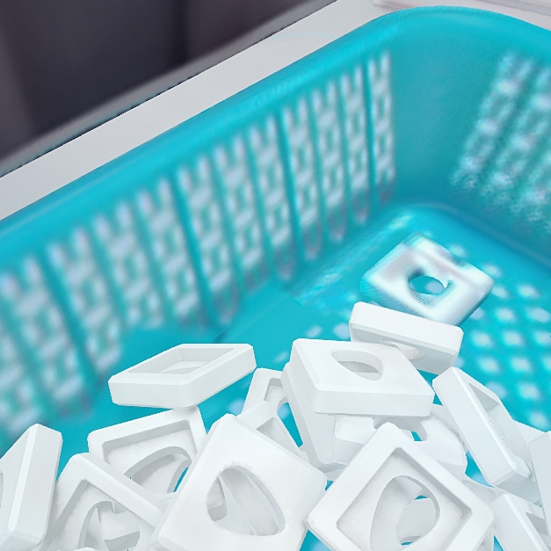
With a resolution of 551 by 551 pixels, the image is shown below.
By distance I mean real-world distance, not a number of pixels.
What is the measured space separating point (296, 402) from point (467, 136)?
0.118 metres

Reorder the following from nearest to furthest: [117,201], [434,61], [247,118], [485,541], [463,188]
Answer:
[485,541] → [117,201] → [247,118] → [434,61] → [463,188]

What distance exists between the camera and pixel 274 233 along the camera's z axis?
0.214 metres

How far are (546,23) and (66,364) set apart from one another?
0.967 ft

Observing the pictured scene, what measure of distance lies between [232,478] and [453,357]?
6.8 cm

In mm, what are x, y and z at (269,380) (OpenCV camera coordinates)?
(-2, 29, 194)

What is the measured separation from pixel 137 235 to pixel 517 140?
0.424ft

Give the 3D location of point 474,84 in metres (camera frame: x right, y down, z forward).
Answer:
(0.065, -0.063, 0.229)

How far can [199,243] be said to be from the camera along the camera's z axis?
0.192 m

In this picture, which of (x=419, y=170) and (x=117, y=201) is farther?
(x=419, y=170)

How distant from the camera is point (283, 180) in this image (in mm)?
208

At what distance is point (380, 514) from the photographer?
149mm

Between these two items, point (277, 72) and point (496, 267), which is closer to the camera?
point (277, 72)

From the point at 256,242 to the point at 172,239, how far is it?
1.29 inches

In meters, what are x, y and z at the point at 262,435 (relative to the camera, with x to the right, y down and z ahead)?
(-0.003, 0.034, 0.147)

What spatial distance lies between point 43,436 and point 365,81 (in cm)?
14.0

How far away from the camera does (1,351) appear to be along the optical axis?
16.0 cm

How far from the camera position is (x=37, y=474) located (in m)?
0.144

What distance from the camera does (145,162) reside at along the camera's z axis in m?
0.170

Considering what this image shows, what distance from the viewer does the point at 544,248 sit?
0.236 meters

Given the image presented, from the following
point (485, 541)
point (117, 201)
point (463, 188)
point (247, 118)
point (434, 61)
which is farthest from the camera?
point (463, 188)

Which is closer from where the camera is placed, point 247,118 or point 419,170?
point 247,118

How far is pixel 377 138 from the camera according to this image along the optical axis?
234 millimetres
